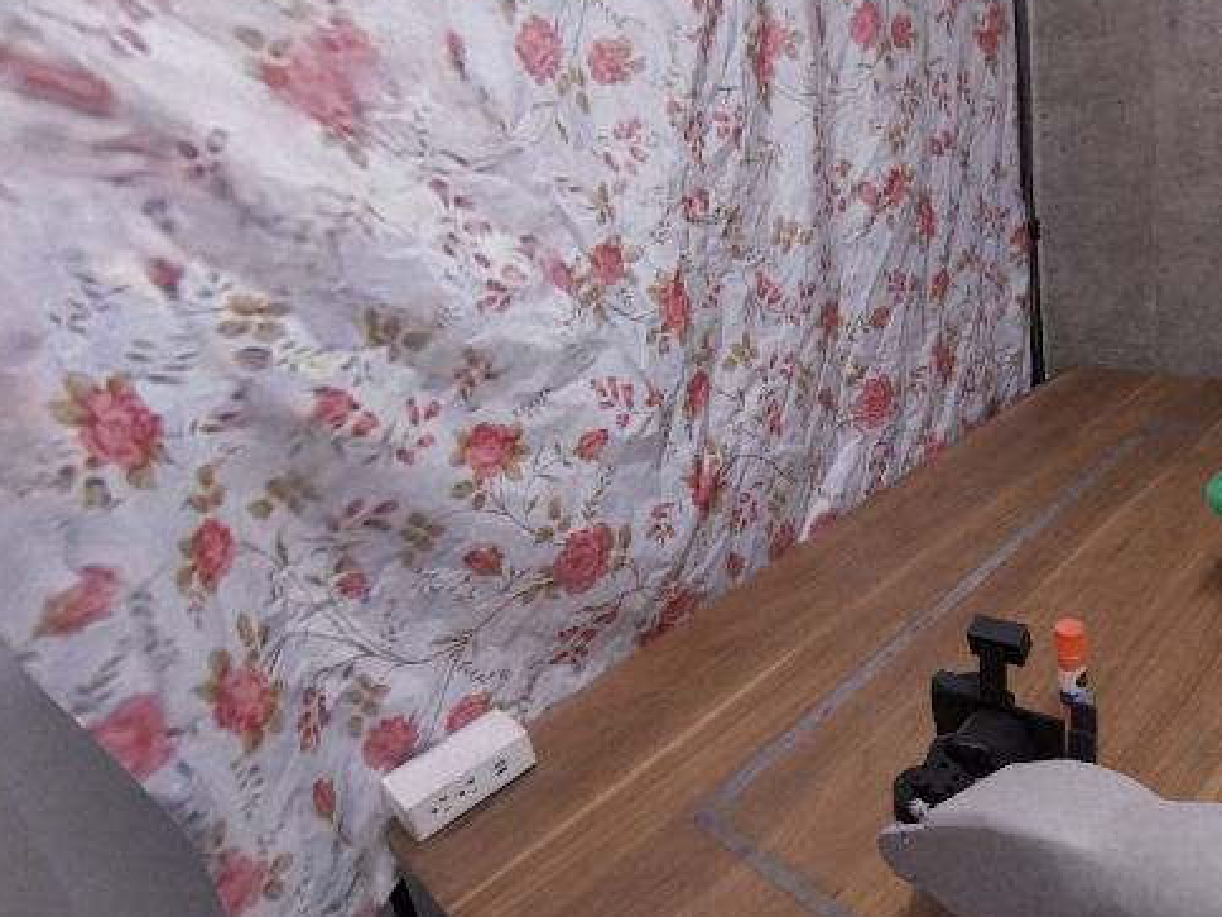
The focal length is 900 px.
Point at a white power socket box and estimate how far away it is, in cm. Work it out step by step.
Position in the image: (468, 771)
Edge pixels: (439, 743), (480, 803)
Span in the image = √((480 - 439)² + (803 - 743)²) = 73 px
Physical span ≈ 7.9 cm
Depth = focal length · physical span / span in the image = 900 · 7.9 / 73 = 97.4 cm
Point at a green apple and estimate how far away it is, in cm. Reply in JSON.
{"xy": [1218, 498], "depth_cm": 95.9}
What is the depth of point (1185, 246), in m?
1.587
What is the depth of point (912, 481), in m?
1.459
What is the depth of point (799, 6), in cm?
119.1
